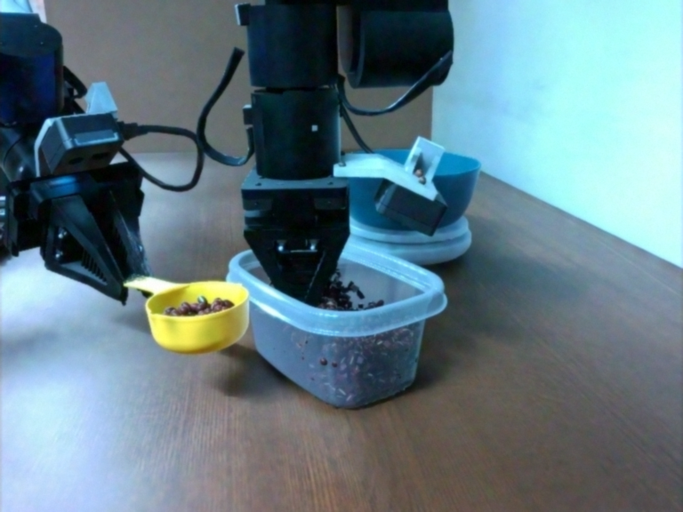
For this image, determine the depth of the translucent plastic container at column 269, row 323.
=> 46.0 centimeters.
Give an estimate of the distance between the yellow scoop at column 169, row 330 and the translucent plastic container at column 269, row 323.
=> 8.6 centimeters.
Does the yellow scoop at column 169, row 330 fall at a range of less than 75 centimeters from the camera? Answer yes or no.
=> Yes.
What is the distance between the spot at column 562, row 176 and the spot at column 552, row 101, measured point to point?
=> 11.4 centimeters.
I want the depth gap: how far behind the spot at column 21, row 268 is the spot at column 381, row 131?
=> 79.7 centimeters.
Depth estimate for the spot at column 438, row 373, please.
=> 48.1 centimeters.
From the camera's point of view, is the spot at column 570, row 316 more than 100 centimeters away? Answer yes or no.
=> No.
